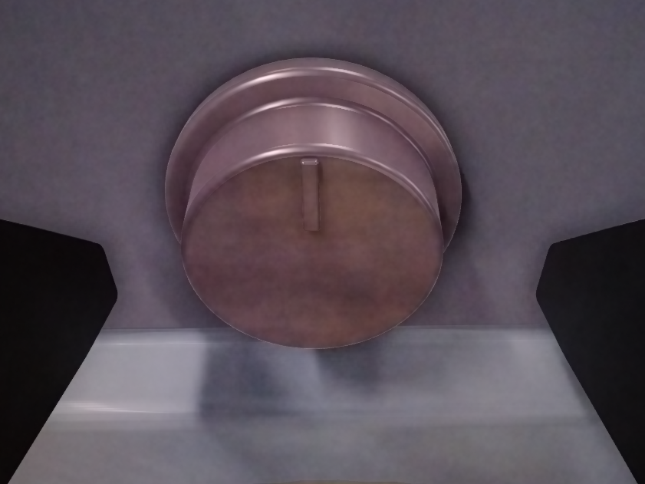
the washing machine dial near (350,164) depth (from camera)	0.063 metres
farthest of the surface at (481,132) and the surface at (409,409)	the surface at (409,409)
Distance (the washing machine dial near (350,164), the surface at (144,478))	0.098 metres
